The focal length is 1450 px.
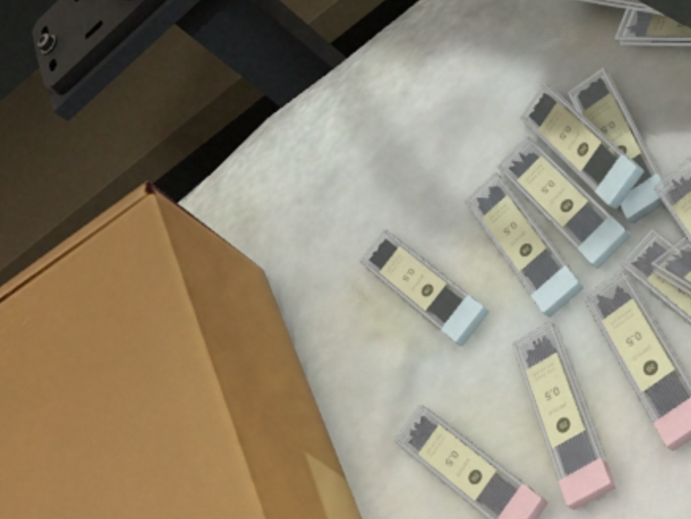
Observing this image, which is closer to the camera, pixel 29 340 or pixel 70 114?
pixel 29 340

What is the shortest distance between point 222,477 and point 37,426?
0.097 m

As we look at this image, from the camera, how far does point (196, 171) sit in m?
2.086

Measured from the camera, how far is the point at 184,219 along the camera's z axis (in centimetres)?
60.9

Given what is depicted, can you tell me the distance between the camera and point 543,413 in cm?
53.8

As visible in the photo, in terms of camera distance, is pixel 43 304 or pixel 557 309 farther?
pixel 43 304

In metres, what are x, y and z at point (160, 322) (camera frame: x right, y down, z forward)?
(-0.071, 0.024, 0.560)

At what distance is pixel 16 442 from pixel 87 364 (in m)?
0.042

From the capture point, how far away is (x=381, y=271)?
622 mm

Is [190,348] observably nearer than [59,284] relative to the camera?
Yes

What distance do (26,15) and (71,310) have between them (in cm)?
131.2

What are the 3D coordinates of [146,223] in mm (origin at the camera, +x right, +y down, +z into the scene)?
(-81, -14, 588)

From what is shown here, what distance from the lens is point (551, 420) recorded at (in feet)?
1.755

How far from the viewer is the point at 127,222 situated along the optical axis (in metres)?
0.594

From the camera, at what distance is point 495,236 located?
591 mm

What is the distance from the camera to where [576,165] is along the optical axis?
1.897 ft

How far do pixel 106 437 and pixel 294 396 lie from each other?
0.084 m
